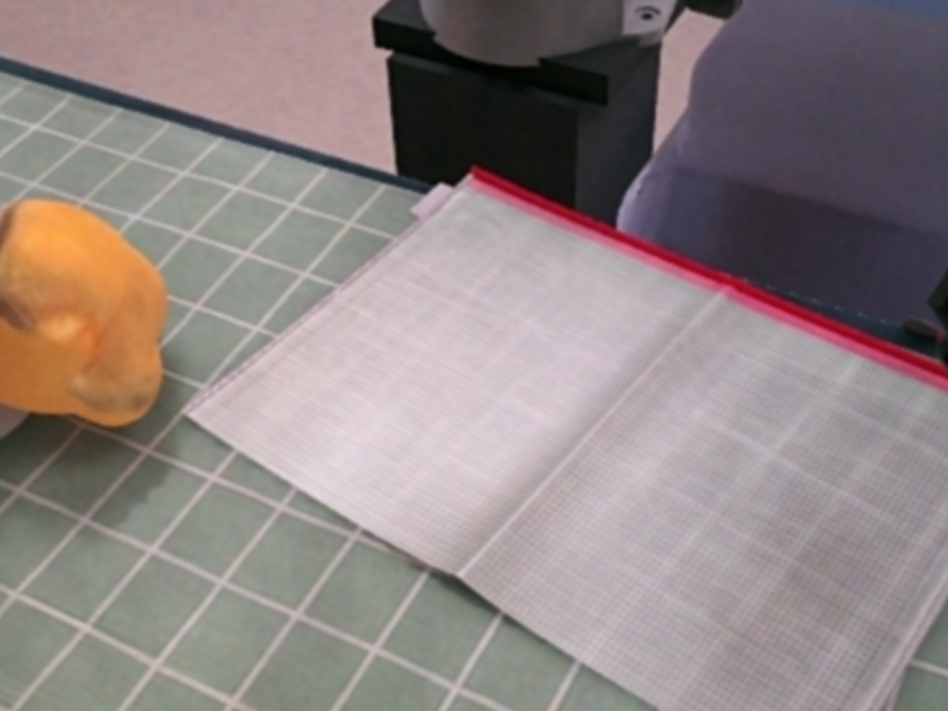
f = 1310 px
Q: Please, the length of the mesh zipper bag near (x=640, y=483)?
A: 33.9 cm.
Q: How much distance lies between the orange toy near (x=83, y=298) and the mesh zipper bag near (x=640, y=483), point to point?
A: 26.2 cm.
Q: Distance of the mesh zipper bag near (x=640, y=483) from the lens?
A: 59.9 cm.
